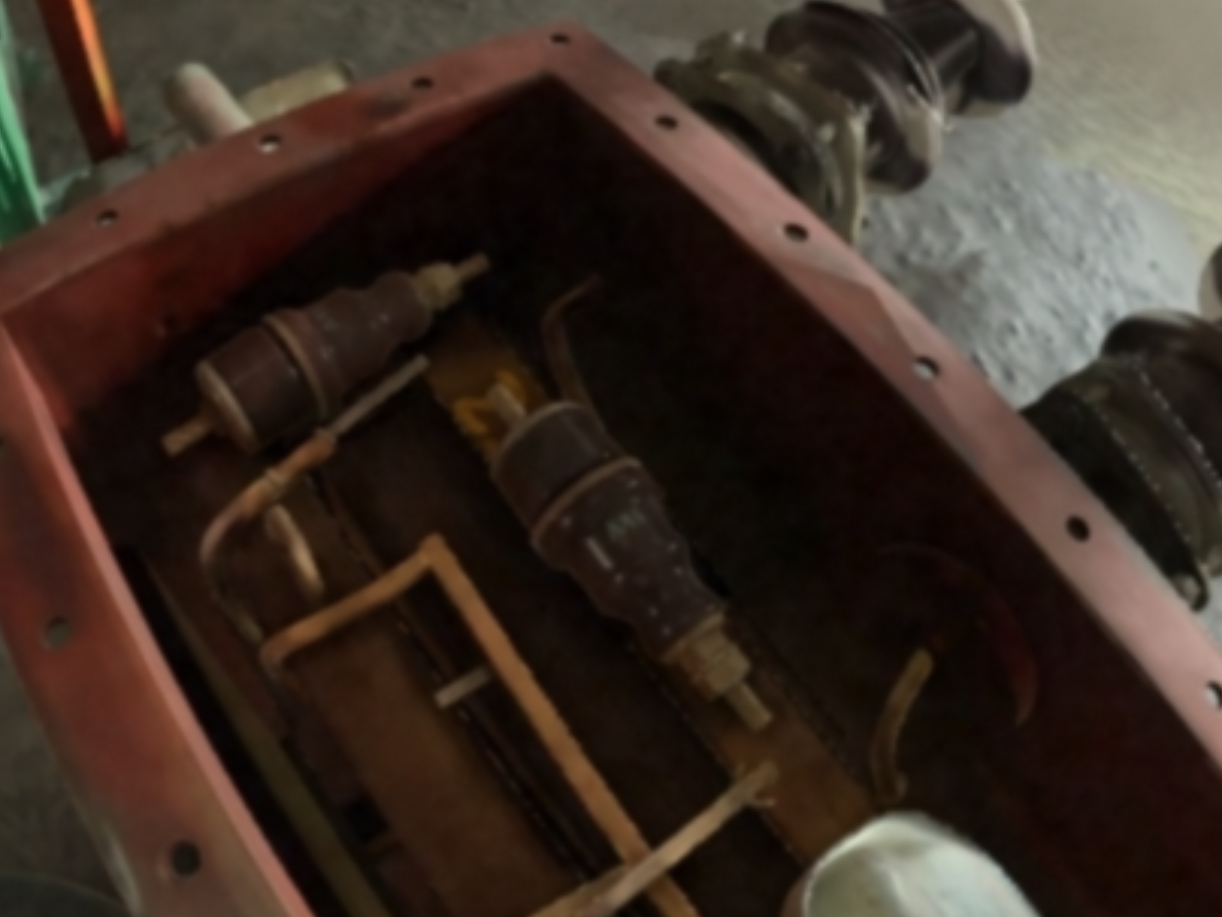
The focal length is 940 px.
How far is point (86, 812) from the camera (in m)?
0.231
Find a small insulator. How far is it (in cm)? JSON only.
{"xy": [588, 537], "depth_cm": 34.6}
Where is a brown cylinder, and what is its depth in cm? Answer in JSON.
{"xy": [249, 382], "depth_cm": 36.1}
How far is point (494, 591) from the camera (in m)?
0.373
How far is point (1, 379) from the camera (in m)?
0.289
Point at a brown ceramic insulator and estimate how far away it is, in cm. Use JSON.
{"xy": [355, 343], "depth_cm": 38.8}
